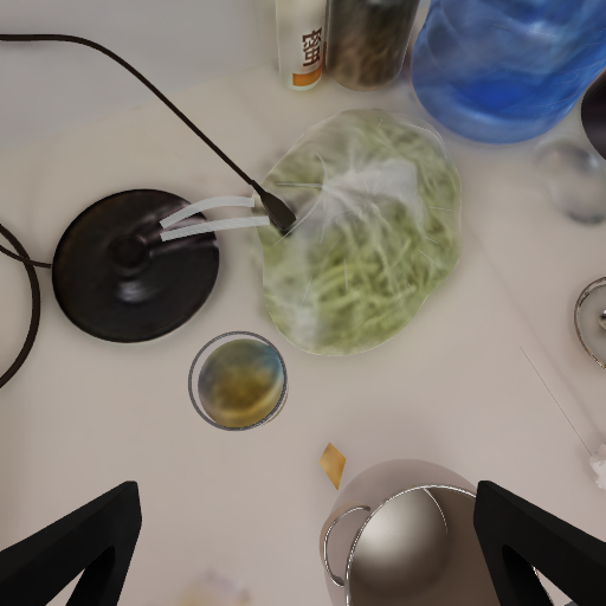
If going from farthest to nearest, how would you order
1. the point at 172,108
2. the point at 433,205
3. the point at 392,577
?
the point at 433,205 > the point at 172,108 > the point at 392,577

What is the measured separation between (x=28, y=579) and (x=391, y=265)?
0.309 meters

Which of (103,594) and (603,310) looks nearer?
(103,594)

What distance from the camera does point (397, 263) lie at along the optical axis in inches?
13.32

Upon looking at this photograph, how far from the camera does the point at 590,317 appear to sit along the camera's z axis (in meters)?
0.374

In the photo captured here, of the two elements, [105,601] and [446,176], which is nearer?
[105,601]

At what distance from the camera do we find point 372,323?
34.4cm

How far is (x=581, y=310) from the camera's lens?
1.233ft

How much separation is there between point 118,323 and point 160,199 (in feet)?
0.423

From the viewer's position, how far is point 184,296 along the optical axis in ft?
1.182

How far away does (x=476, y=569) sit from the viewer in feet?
0.947

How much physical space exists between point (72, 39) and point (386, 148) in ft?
0.928

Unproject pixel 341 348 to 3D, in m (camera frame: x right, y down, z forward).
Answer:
(0.034, 0.040, 0.347)

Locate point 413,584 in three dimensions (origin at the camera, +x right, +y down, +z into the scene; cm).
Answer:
(8.7, 22.1, 30.9)

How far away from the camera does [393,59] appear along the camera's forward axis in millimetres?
413

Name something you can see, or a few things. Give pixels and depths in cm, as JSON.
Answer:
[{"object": "white sauce bottle", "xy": [309, 23], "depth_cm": 37.2}, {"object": "glass cup", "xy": [251, 394], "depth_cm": 29.1}, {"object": "black power cord", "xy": [282, 223], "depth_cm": 34.0}]

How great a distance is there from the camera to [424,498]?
0.327 metres

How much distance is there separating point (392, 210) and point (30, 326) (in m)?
0.342
